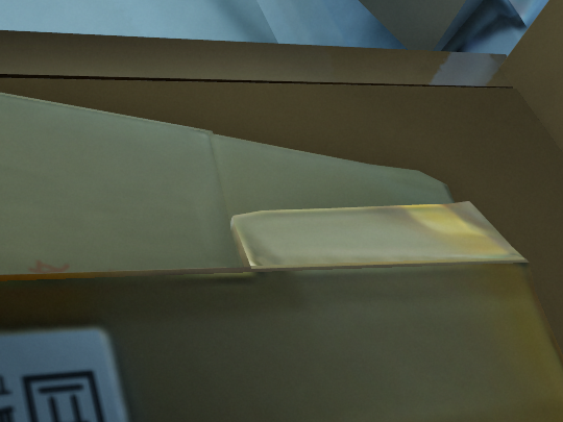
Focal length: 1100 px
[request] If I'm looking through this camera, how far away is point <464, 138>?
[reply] 37.2 cm.
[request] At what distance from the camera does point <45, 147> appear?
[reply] 27.4 cm.
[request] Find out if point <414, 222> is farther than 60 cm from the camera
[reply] No.
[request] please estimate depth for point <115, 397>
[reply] 19.3 cm.
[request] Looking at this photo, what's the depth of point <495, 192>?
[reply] 35.8 cm.
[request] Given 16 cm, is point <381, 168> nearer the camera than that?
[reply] No.
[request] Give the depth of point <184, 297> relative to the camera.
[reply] 21.1 cm.
